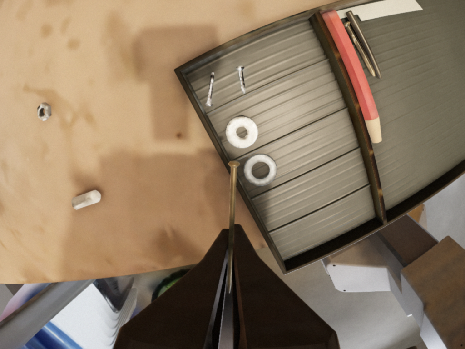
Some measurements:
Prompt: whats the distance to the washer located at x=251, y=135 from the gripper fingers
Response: Approximately 0.057 m

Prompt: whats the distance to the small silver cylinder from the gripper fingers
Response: Approximately 0.100 m

